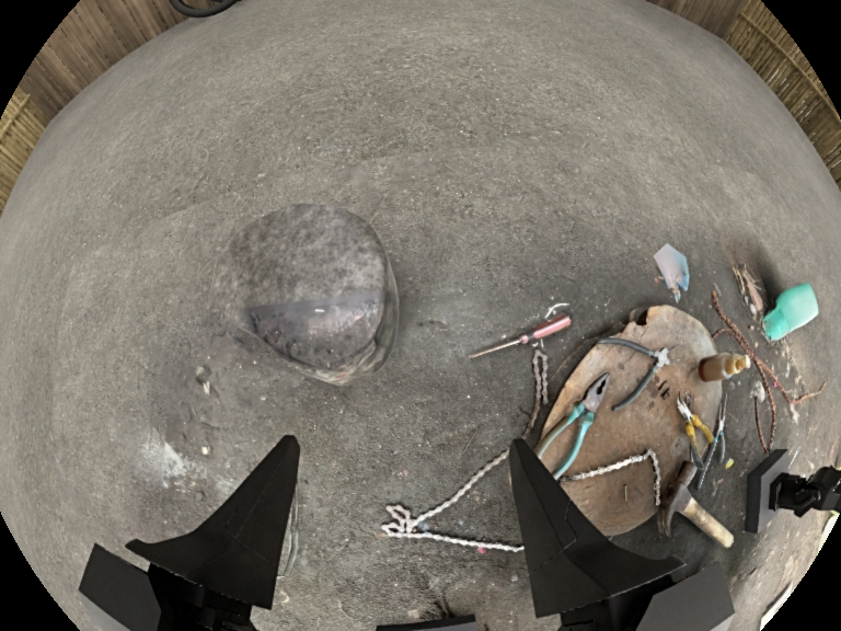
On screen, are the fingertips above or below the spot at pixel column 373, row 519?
above

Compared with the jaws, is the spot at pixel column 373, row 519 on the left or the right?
left

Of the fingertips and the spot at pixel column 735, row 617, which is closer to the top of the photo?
the fingertips

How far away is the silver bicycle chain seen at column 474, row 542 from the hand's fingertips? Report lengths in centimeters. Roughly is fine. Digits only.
36

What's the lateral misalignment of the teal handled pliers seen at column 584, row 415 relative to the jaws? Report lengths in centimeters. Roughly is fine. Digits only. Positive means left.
-21

